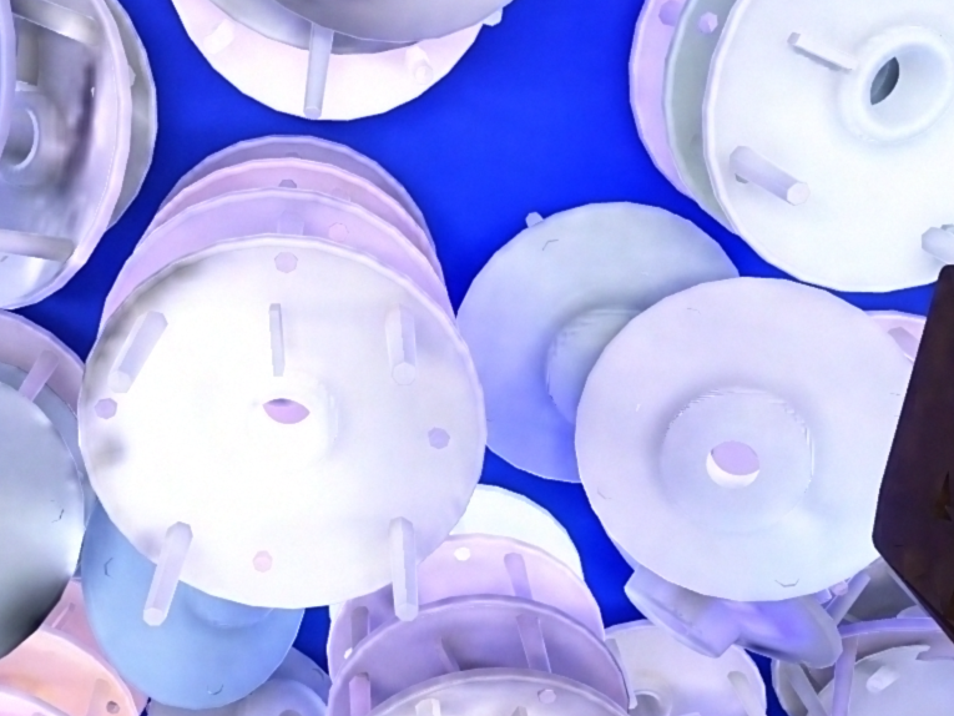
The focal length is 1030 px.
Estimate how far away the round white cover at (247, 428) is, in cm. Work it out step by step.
Real size ≈ 8.5 cm
Edges: (78, 432), (486, 424)
Size in the image = √((486 − 78)² + (432 − 424)²) = 408 px
Depth = focal length × real size ÷ size in the image = 1030 × 8.5 ÷ 408 = 21.5 cm
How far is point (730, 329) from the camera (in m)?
0.250
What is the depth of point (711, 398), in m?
0.245
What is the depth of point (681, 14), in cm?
23.0
